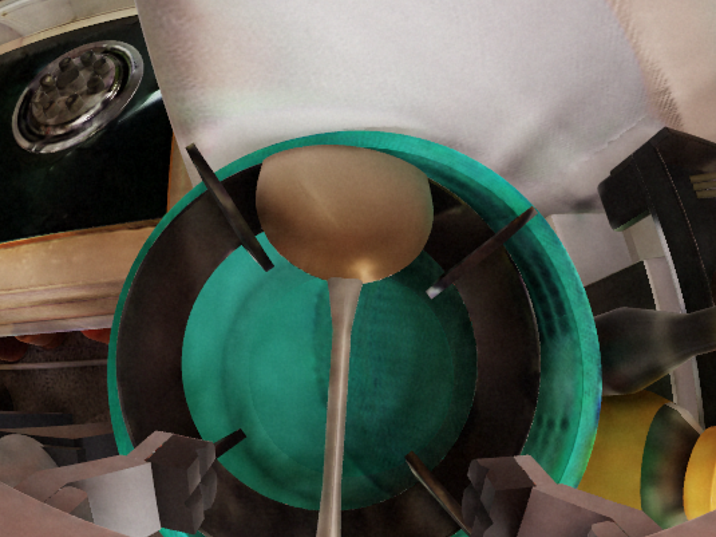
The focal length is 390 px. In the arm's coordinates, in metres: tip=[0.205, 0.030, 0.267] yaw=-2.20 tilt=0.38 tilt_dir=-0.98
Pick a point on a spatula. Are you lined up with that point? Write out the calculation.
Spatula: at (333, 212)
Where the gripper would land: (304, 423)
Error right in the picture ≈ -0.003 m
Error up in the picture ≈ 0.101 m
Picture right, in the arm's axes = (cos(yaw), sin(yaw)) = (cos(-2.20), sin(-2.20)) = (-0.589, -0.808)
Picture up, in the arm's axes = (-sin(yaw), cos(yaw)) = (0.808, -0.589)
Move = error right · picture right + error up · picture up = -0.003 · (-0.589, -0.808) + 0.101 · (0.808, -0.589) = (0.083, -0.057) m
New position = tip + move = (0.205, 0.030) + (0.083, -0.057) = (0.288, -0.027) m
Length of the move = √(0.083² + (-0.057)²) = 0.101 m
Lined up (within 0.02 m)? 0.101 ≥ 0.02, so no
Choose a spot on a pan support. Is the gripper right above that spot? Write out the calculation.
Pan support: at (509, 307)
Where the gripper would land: (304, 423)
Error right in the picture ≈ 0.110 m
Error up in the picture ≈ 0.077 m
Picture right, in the arm's axes = (cos(yaw), sin(yaw)) = (cos(-2.20), sin(-2.20)) = (-0.589, -0.808)
Picture up, in the arm's axes = (-sin(yaw), cos(yaw)) = (0.808, -0.589)
Move = error right · picture right + error up · picture up = 0.110 · (-0.589, -0.808) + 0.077 · (0.808, -0.589) = (-0.003, -0.134) m
New position = tip + move = (0.205, 0.030) + (-0.003, -0.134) = (0.202, -0.104) m
Length of the move = √((-0.003)² + (-0.134)²) = 0.134 m
Lined up (within 0.02 m)? 0.134 ≥ 0.02, so no
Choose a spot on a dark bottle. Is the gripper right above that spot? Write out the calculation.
Dark bottle: at (629, 359)
Where the gripper would land: (304, 423)
Error right in the picture ≈ 0.197 m
Error up in the picture ≈ 0.046 m
Picture right, in the arm's axes = (cos(yaw), sin(yaw)) = (cos(-2.20), sin(-2.20)) = (-0.589, -0.808)
Picture up, in the arm's axes = (-sin(yaw), cos(yaw)) = (0.808, -0.589)
Move = error right · picture right + error up · picture up = 0.197 · (-0.589, -0.808) + 0.046 · (0.808, -0.589) = (-0.079, -0.186) m
New position = tip + move = (0.205, 0.030) + (-0.079, -0.186) = (0.126, -0.156) m
Length of the move = √((-0.079)² + (-0.186)²) = 0.202 m
Lined up (within 0.02 m)? 0.202 ≥ 0.02, so no
